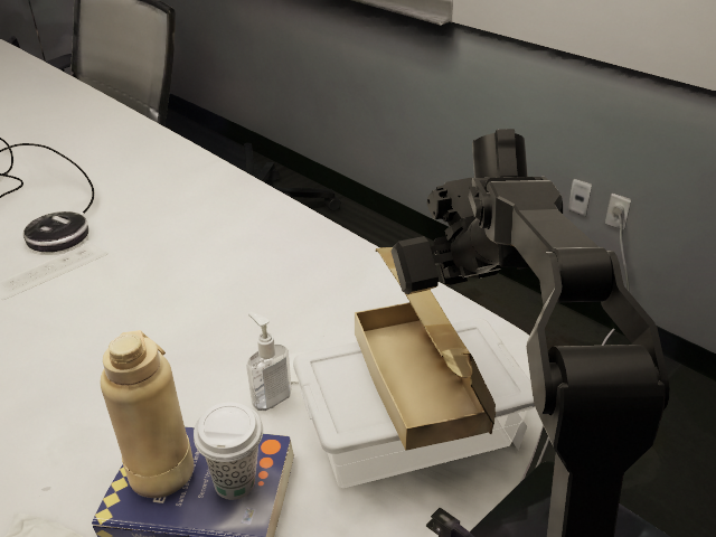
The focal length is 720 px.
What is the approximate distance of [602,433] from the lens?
1.567 feet

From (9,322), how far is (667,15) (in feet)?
5.750

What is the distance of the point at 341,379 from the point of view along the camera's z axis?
108.8 centimetres

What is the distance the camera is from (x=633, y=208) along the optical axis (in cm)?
223.8

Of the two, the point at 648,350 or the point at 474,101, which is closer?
the point at 648,350

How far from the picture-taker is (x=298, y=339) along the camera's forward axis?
134.9 centimetres

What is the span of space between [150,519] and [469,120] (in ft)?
6.316

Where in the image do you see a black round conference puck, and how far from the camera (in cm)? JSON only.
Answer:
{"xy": [72, 233], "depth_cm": 159.8}

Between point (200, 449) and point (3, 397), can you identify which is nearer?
point (200, 449)

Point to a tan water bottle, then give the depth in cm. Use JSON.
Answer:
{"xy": [148, 455], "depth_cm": 95.6}

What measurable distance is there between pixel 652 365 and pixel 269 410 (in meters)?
0.826

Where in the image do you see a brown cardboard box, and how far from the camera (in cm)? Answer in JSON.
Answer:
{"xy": [454, 407], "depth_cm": 103.4}

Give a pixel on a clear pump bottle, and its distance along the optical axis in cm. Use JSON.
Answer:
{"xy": [269, 367], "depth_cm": 114.8}

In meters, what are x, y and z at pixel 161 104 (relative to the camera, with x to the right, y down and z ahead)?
(-0.615, -0.513, 2.254)

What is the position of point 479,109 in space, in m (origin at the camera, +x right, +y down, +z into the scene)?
(0.423, -0.555, 2.506)

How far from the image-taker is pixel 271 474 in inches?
40.93

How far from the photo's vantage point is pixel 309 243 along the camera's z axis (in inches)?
63.55

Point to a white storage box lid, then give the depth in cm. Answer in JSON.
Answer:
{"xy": [341, 374], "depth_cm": 109.8}

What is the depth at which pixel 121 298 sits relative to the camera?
145.6 cm

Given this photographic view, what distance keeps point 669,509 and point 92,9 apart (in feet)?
7.631

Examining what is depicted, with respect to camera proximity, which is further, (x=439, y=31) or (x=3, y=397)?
(x=439, y=31)

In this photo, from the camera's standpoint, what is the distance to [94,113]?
7.254 ft
